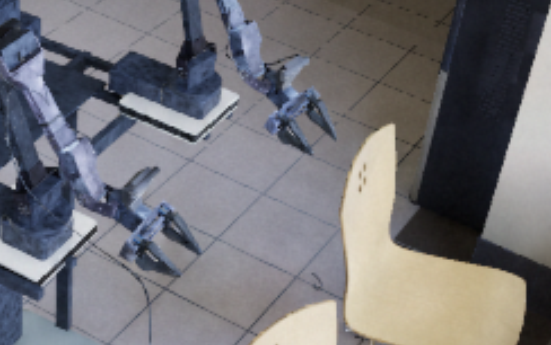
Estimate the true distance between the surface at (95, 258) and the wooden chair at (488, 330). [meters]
1.32 meters.
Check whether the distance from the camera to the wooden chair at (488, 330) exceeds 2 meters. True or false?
True.
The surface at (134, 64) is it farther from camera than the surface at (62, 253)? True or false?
True.
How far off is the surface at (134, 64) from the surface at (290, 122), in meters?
0.46 meters.
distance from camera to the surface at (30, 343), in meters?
3.25 meters.
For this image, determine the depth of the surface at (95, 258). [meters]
3.84 meters.
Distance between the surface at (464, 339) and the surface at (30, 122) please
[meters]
1.22 meters.
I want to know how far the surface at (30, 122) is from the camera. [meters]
2.69 meters.
